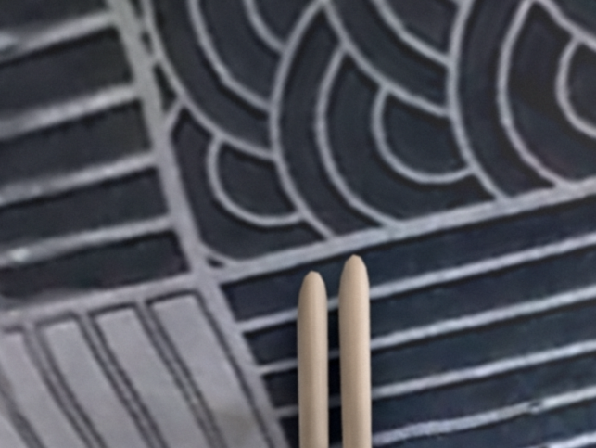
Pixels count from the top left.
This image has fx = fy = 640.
> Camera-to-beige chopstick at 316,289 range (inches)?
around 4.1 inches
> Determine the distance from the beige chopstick at 316,289 to pixel 311,441. Report lengths in inches.
around 1.2 inches
> Pixel 317,336 is how far from the camera (inches)?
around 4.2 inches
> Depth estimate for pixel 361,353, please. Report lengths in inches.
around 4.3 inches
> Distance of pixel 366,431 from the lens (inches)?
around 4.5 inches
> Can you tell how far pixel 299,424 is from the camera (inches)?
around 4.5 inches
> I need to know if pixel 346,358 is closer than 2 inches to the camera. (yes/no)
no
> What is the distance between the camera and pixel 363,290 (inches)?
around 4.1 inches
